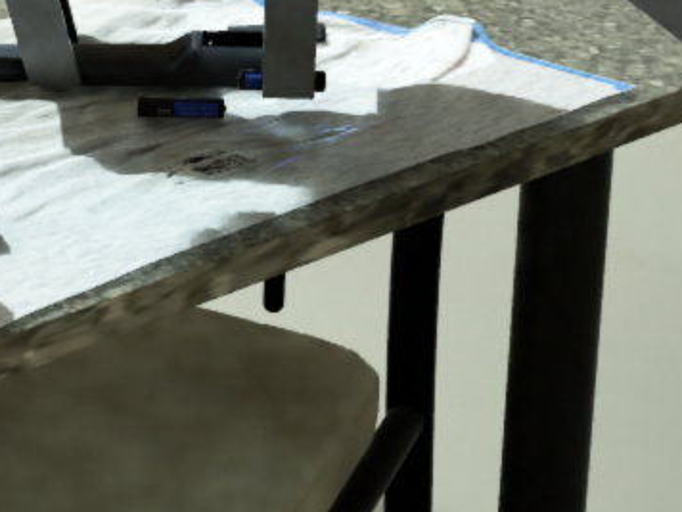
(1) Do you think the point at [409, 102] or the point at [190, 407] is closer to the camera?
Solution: The point at [409, 102]
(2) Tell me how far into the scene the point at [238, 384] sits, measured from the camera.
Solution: 2.21 meters
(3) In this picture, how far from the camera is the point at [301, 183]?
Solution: 1.70 meters
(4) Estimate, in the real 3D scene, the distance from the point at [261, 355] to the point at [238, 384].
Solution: 0.05 meters
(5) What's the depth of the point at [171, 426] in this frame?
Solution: 2.15 meters
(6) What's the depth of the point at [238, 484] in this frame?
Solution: 2.08 meters
